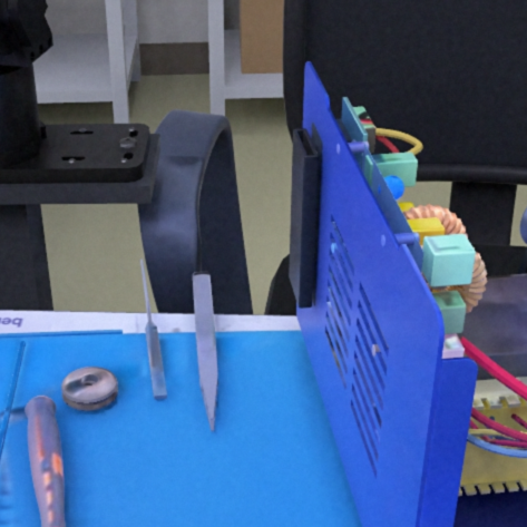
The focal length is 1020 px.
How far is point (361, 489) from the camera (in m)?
0.361
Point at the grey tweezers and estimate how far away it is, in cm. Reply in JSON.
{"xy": [204, 325], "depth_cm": 48.2}
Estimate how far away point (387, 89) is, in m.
1.065
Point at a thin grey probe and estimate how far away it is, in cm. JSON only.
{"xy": [153, 340], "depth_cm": 47.7}
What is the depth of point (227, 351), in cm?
47.3
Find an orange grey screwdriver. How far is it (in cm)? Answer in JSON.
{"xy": [47, 493], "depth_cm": 38.1}
